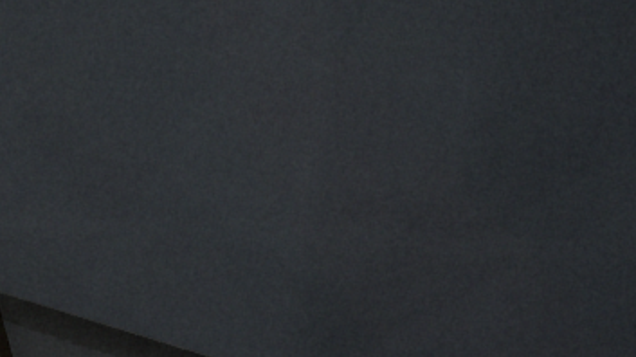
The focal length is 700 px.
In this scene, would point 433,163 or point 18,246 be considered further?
point 18,246

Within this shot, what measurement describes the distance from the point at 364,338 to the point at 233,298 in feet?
0.069

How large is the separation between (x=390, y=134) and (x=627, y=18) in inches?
1.06

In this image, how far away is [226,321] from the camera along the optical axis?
111mm

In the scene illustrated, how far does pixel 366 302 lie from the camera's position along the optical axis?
0.098 metres

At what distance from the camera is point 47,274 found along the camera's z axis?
0.397 feet

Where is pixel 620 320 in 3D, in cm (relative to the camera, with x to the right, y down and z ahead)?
(3.6, 1.7, 8.5)

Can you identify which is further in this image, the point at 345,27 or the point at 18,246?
the point at 18,246

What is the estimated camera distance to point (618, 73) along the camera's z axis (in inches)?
2.77

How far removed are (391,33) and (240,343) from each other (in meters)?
0.059

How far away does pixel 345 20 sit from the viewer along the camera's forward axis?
0.077m

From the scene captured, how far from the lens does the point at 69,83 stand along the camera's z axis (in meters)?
0.095

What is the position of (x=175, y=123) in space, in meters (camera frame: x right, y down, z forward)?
(-0.019, -0.007, 0.093)

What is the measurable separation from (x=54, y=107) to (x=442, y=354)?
6.5cm

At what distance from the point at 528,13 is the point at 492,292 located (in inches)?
1.42

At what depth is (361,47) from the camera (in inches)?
3.07

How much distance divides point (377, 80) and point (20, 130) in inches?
2.24

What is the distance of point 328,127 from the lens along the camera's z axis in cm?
8.5

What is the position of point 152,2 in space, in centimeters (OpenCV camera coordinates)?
(-2.0, -2.1, 8.4)

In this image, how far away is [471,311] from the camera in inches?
3.63
